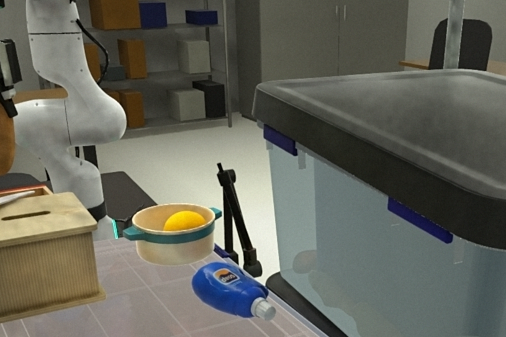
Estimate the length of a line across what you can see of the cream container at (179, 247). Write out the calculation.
True size ≈ 13.4 cm
Edge pixels: (122, 234), (214, 234)
Apparent size = 214 − 122 = 92 px
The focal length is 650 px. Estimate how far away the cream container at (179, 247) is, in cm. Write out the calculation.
Distance from the camera = focal length × true size ÷ apparent size = 650 × 13.4 ÷ 92 = 94.7 cm
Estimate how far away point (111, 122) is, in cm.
147.1
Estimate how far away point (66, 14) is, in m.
1.375
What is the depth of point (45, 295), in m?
0.829
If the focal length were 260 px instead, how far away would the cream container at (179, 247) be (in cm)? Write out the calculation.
Distance from the camera = focal length × true size ÷ apparent size = 260 × 13.4 ÷ 92 = 37.9 cm
